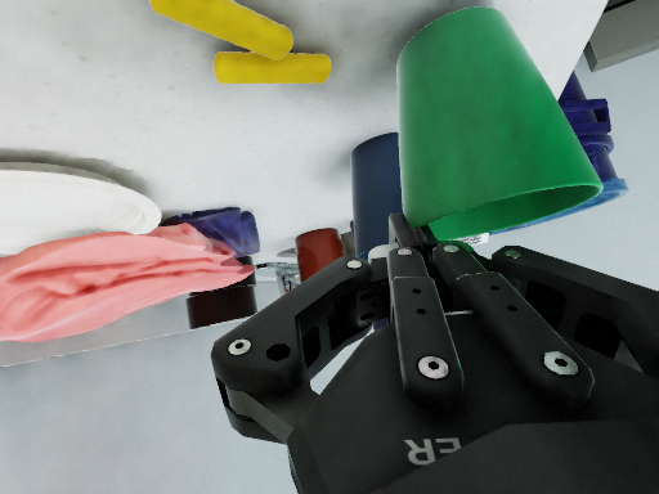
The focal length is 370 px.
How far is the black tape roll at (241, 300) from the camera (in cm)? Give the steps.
True span ≈ 10.9 cm
Edges: (186, 313), (256, 300)
Apparent span = √((256 - 186)² + (313 - 300)²) = 71 px
Distance = focal length · true span / apparent span = 370 · 10.9 / 71 = 56.8 cm
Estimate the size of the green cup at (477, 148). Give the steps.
True span ≈ 10.5 cm
Edges: (419, 31), (516, 225)
Apparent span = √((516 - 419)² + (225 - 31)²) = 217 px
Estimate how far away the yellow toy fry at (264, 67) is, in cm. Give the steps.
True span ≈ 5.2 cm
Edges: (213, 67), (331, 67)
Apparent span = 331 - 213 = 118 px
Distance = focal length · true span / apparent span = 370 · 5.2 / 118 = 16.3 cm
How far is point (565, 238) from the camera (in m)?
1.572
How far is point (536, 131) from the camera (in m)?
0.128
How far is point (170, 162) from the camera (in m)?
0.243
